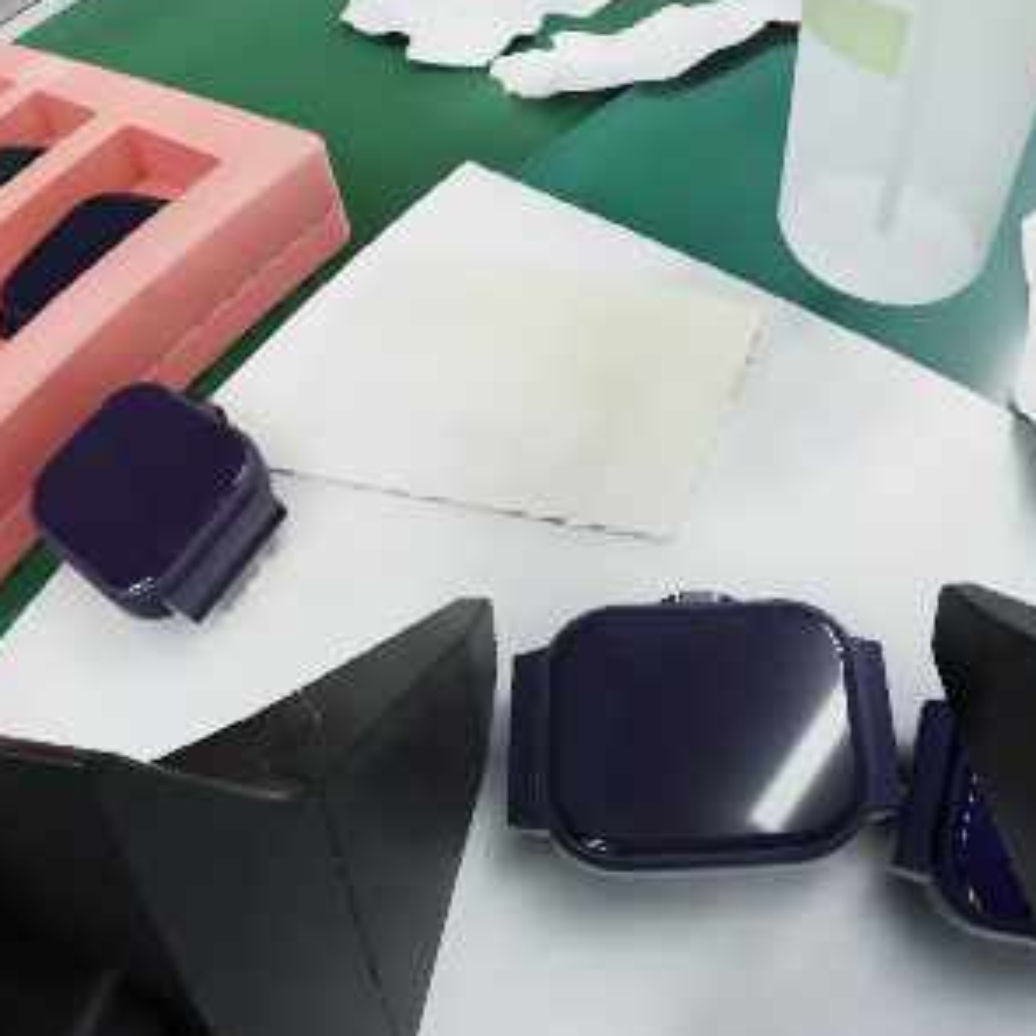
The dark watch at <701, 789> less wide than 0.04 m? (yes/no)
no

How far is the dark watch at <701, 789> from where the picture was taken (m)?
about 0.119 m

